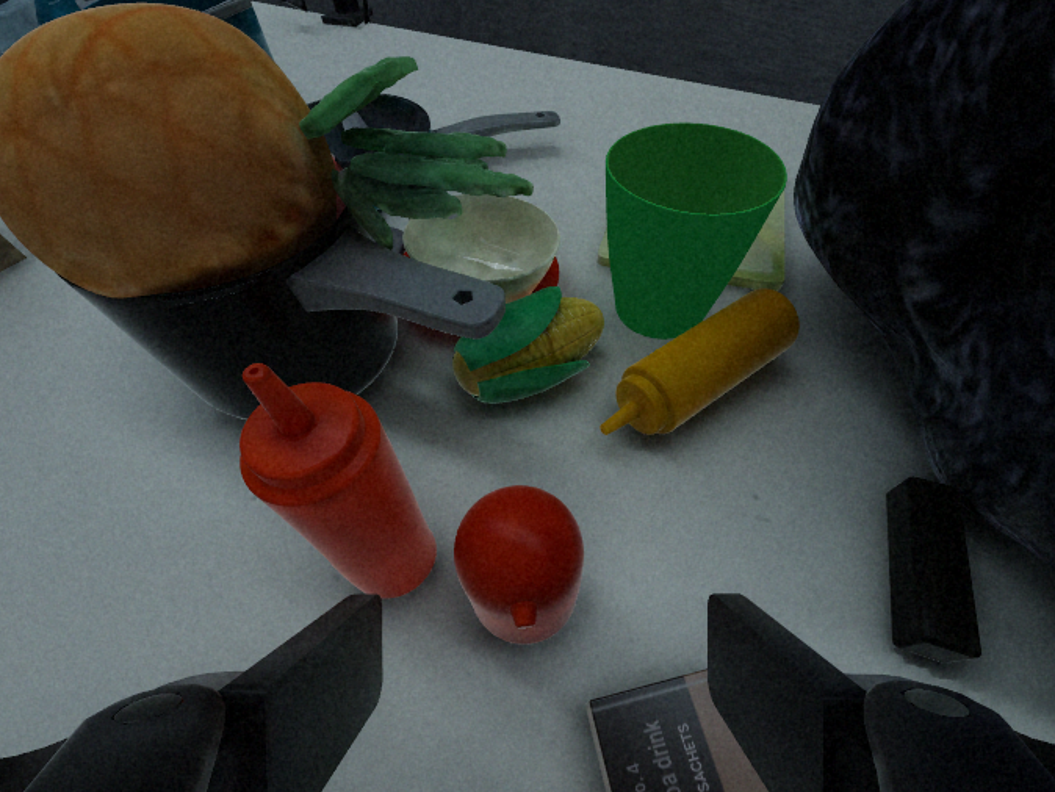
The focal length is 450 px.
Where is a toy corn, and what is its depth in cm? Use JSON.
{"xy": [548, 320], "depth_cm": 20.2}
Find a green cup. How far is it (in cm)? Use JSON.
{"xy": [658, 190], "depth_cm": 23.6}
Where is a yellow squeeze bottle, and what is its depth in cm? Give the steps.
Location: (764, 316)
Opposite edges: (677, 336), (716, 399)
Size in pixels = √((716 - 677)² + (399 - 336)²) = 74 px
Physical size ≈ 3.4 cm
Depth = focal length × physical size / size in pixels = 450 × 3.4 / 74 = 20.7 cm
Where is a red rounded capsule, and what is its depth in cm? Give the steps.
Location: (514, 601)
Opposite edges: (455, 565), (583, 565)
Size in pixels = 583 - 455 = 128 px
Physical size ≈ 3.8 cm
Depth = focal length × physical size / size in pixels = 450 × 3.8 / 128 = 13.4 cm
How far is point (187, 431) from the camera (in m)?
0.224
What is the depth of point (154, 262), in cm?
13.9
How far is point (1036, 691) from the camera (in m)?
0.158
